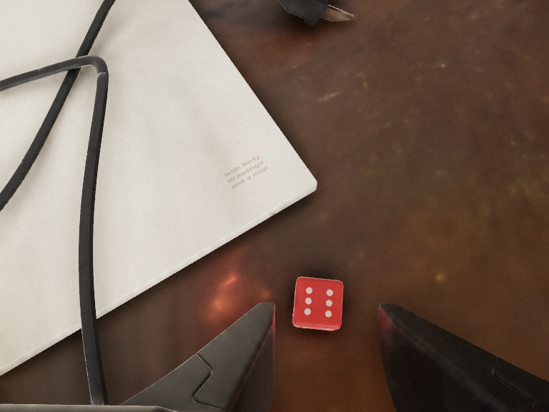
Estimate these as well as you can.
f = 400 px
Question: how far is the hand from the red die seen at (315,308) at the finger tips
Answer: Around 1.1 cm to the red die seen at (315,308).

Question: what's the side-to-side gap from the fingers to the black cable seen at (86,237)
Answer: It's 6.5 cm to the left.

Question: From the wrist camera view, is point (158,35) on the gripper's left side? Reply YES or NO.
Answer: YES

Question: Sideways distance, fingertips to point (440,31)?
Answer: My estimate is 5.2 cm to the right.

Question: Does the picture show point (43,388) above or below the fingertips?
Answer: In the picture, point (43,388) is below the fingertips.

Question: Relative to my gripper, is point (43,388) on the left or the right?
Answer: Left, as far as I can tell.

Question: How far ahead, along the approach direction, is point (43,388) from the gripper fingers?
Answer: 1.1 cm from the fingertips.

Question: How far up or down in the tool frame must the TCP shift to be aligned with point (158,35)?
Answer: The up/down offset of point (158,35) from the tool axis, in the tool frame, is 8.4 cm up.

